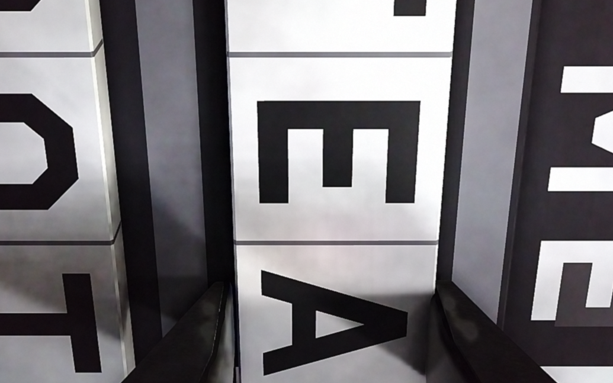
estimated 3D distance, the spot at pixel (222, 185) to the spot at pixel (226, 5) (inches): 0.9
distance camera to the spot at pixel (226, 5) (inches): 3.6
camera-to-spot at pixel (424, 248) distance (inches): 4.0
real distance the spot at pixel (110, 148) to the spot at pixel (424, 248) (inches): 1.4
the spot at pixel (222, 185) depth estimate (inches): 4.1
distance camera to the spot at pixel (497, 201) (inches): 4.2
